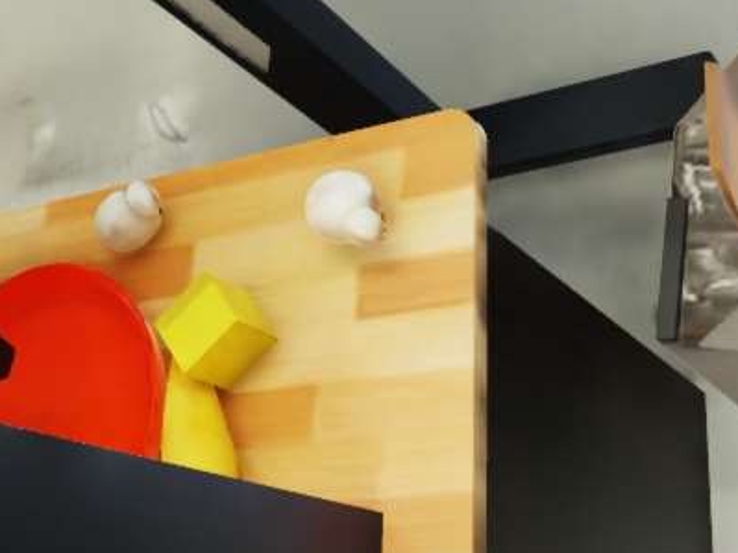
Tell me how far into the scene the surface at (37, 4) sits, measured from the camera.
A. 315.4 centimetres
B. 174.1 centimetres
B.
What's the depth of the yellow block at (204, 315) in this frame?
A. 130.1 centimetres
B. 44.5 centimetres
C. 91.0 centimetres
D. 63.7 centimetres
D.
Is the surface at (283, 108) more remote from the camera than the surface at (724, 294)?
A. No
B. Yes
B.
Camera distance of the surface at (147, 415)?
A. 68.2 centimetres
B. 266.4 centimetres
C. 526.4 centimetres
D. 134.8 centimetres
A.
